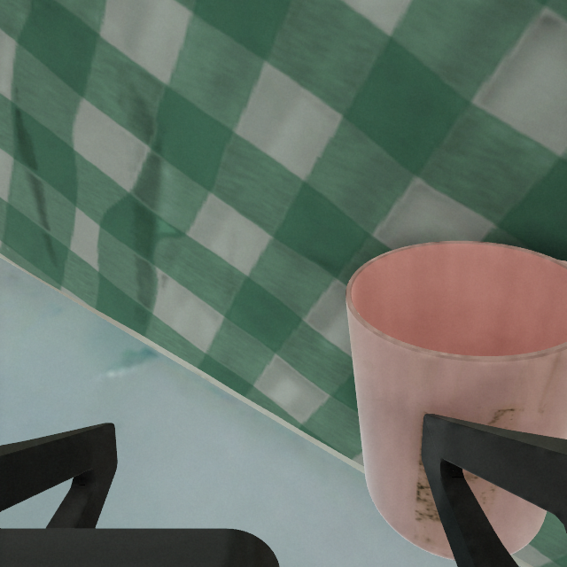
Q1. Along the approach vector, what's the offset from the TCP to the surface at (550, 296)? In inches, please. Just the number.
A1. 1.3

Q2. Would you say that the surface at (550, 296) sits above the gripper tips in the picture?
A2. yes

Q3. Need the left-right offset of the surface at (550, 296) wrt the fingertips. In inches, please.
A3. 3.9 to the right

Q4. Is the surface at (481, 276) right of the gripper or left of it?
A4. right

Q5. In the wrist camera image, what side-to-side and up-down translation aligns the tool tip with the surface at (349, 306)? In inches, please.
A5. 1.0 to the right; 1.4 up

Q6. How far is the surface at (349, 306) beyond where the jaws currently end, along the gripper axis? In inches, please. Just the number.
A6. 0.8

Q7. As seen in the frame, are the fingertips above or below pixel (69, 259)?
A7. below

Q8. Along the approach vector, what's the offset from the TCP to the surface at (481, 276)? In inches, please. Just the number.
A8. 2.2

